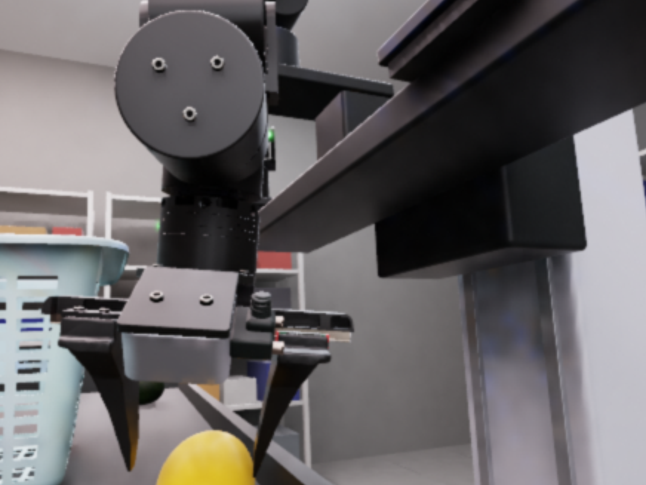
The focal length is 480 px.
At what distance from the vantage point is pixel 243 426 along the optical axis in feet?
1.50

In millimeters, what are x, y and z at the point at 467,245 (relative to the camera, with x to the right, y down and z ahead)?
(138, 4, 487)

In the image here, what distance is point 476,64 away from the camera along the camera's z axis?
0.989 ft

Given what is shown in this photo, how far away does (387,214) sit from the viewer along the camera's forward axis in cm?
60.3

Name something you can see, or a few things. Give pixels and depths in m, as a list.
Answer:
- yellow mango [209, 460]: 0.241 m

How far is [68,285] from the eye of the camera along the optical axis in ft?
1.14

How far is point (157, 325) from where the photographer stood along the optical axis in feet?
0.56

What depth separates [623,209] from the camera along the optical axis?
21.85 inches

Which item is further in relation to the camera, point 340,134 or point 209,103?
point 340,134

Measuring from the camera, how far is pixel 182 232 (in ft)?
0.81

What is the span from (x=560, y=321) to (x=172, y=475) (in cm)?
42.3

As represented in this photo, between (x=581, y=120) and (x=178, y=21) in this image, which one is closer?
(x=178, y=21)

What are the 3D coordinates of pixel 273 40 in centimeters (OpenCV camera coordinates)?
(-2.9, -11.1, 27.2)

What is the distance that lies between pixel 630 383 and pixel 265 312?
473mm

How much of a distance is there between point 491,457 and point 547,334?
17.5cm

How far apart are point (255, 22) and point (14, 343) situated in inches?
10.84

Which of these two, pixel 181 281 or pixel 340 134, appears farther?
pixel 340 134

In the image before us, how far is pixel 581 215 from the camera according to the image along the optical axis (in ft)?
1.60
